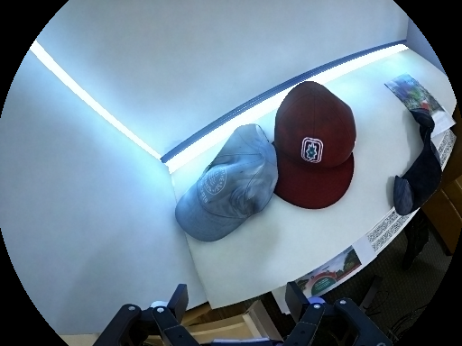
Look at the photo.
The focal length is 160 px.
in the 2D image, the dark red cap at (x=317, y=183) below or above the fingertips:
above
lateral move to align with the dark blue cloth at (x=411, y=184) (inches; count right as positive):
+13.1
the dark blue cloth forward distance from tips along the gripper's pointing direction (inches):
1.3
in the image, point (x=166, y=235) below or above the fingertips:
above
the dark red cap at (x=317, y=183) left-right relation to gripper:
right
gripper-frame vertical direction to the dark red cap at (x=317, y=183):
up
